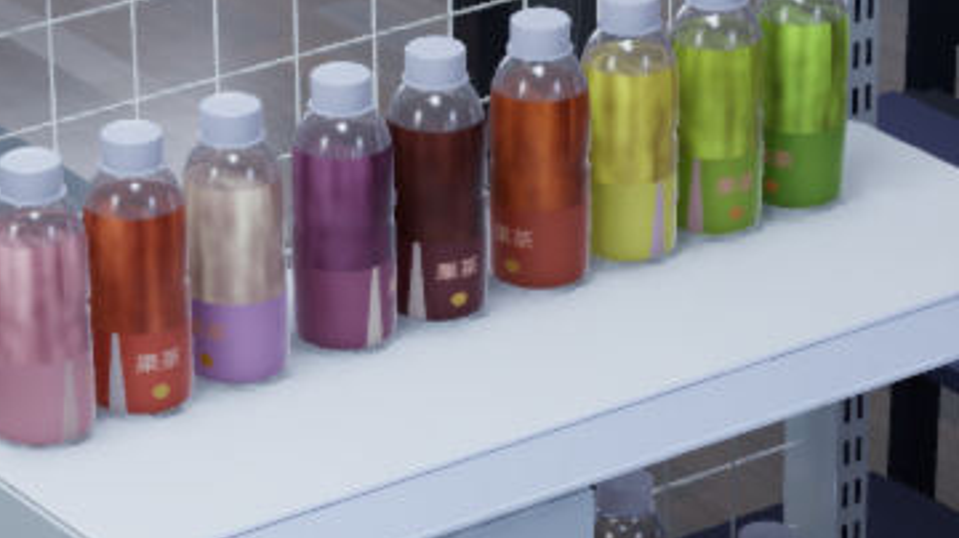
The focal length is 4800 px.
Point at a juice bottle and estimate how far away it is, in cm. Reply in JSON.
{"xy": [22, 246], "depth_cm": 277.0}
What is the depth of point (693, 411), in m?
2.867
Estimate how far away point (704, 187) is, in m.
3.064
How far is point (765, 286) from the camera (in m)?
3.017
